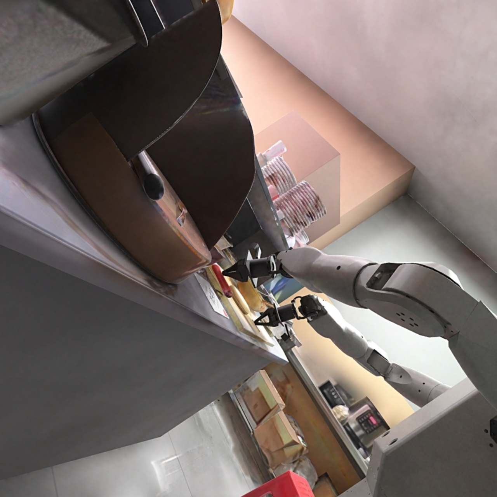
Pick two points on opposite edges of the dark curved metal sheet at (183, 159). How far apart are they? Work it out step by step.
Physical size ~ 35.9 cm
Edges: (119, 57), (227, 229)
Size in pixels = sqrt((227 - 119)**2 + (229 - 57)**2) = 203 px
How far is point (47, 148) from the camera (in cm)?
40.3
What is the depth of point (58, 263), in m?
0.326
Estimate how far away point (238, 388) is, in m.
2.645
